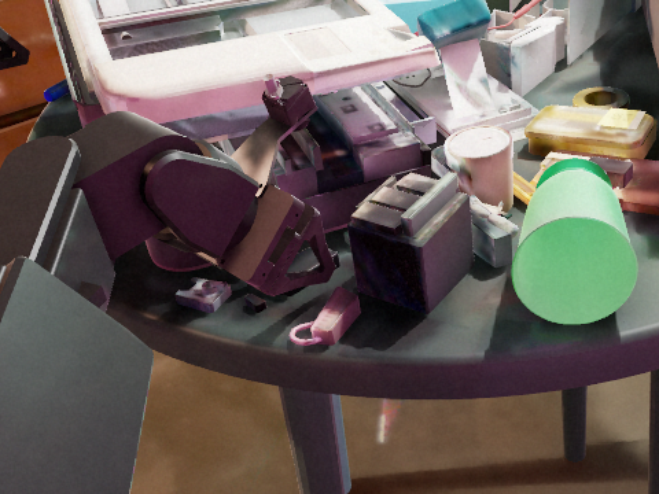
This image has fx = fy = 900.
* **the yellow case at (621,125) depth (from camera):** 0.790 m
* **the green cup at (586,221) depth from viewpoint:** 0.693 m
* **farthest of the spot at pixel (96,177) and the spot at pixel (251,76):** the spot at pixel (251,76)
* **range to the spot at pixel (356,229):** 0.642 m
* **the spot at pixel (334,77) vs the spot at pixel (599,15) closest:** the spot at pixel (334,77)
